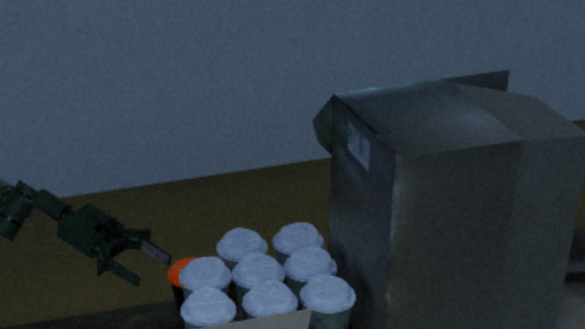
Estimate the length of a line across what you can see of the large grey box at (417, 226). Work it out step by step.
True size ≈ 42.7 cm
Opposite edges: (327, 238), (578, 205)
Size in pixels = √((578 - 327)² + (238 - 205)²) = 253 px
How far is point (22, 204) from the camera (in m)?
2.177
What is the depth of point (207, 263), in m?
1.878
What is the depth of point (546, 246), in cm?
174.3
